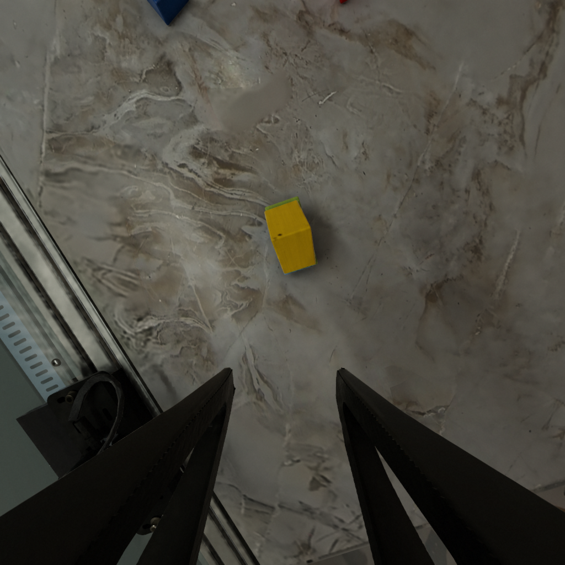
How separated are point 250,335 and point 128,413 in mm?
160

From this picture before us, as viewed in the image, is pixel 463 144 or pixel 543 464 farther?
pixel 543 464

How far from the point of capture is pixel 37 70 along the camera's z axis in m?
0.166

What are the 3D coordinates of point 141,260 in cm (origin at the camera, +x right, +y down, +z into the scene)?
(-14.9, -2.4, 18.8)

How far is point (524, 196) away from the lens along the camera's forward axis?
167 mm

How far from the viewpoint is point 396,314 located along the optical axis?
0.615ft

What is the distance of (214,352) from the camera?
20.0 centimetres

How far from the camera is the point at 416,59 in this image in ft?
0.508

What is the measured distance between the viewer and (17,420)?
8.10 inches

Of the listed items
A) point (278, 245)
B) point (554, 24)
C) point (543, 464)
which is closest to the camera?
point (278, 245)

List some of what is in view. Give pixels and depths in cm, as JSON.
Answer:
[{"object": "yellow block", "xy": [290, 230], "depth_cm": 12.3}]

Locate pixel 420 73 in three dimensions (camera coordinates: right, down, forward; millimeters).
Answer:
(121, -183, 156)

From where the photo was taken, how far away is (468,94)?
15.7cm

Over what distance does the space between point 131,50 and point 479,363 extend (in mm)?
460

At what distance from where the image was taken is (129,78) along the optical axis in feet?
0.539

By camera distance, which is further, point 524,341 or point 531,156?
point 524,341

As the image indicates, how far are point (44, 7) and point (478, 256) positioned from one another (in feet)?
1.519

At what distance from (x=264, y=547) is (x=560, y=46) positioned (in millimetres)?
617
